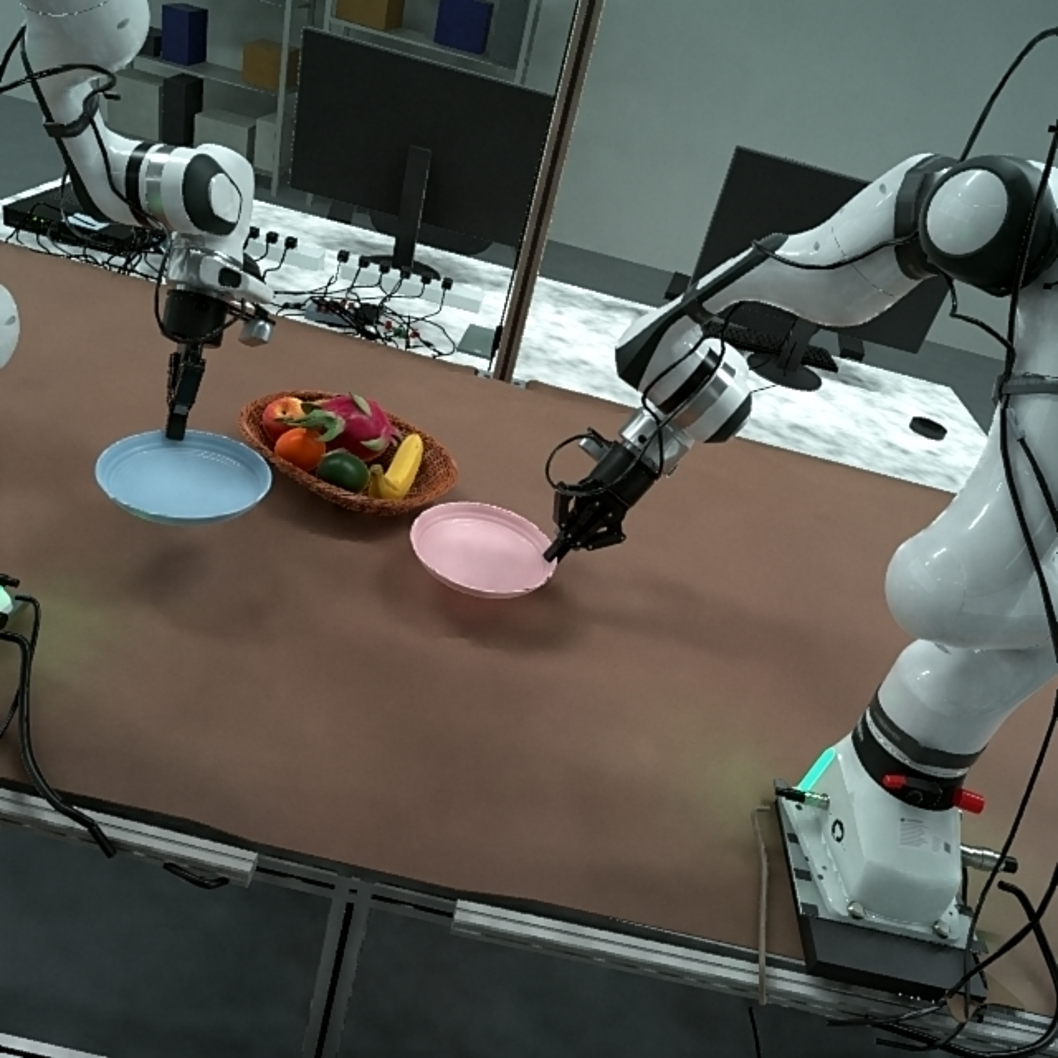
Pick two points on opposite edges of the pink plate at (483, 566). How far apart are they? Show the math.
Actual span: about 19.7 cm
Opposite edges: (411, 530), (553, 570)
Span in pixels = sqrt((553 - 411)^2 + (570 - 530)^2) = 148 px
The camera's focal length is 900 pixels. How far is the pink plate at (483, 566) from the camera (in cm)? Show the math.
Distance = focal length * actual span / span in pixels = 900 * 19.7 / 148 = 119.8 cm
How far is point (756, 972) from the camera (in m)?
0.864
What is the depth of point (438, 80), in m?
2.001
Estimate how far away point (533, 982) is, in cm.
159.3
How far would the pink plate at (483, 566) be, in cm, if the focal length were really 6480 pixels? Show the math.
Distance = focal length * actual span / span in pixels = 6480 * 19.7 / 148 = 862.5 cm
